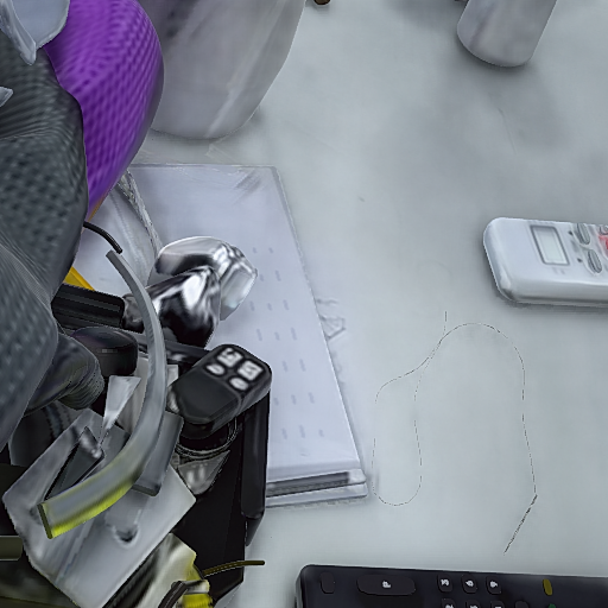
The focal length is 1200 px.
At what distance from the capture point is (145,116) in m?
0.533

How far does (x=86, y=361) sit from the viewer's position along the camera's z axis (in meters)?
0.363

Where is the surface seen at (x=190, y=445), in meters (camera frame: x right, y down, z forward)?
(-0.045, 0.056, 0.475)

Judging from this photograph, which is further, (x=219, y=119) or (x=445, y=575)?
(x=219, y=119)

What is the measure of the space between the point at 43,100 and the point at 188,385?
0.131 metres

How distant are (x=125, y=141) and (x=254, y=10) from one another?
0.094 m

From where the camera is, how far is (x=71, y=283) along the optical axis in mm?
537

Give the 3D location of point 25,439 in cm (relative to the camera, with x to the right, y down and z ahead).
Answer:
(-10.3, 5.0, 44.3)

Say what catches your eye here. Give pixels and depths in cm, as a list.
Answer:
- black key fob [196, 401]: 46.6 cm
- white remote control [568, 265]: 62.2 cm

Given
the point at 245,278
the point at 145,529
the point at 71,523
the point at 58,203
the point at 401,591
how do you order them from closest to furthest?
the point at 71,523, the point at 145,529, the point at 58,203, the point at 401,591, the point at 245,278

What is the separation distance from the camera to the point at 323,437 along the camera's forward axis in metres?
0.527

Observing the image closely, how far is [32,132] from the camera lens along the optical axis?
0.467 m

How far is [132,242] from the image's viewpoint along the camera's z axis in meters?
0.571

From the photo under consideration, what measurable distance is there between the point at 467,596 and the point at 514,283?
0.184 m

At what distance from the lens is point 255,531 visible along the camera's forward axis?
474mm

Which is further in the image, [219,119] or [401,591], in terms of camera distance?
[219,119]

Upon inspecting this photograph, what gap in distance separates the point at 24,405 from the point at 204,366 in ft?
0.508

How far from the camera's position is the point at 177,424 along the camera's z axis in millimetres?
414
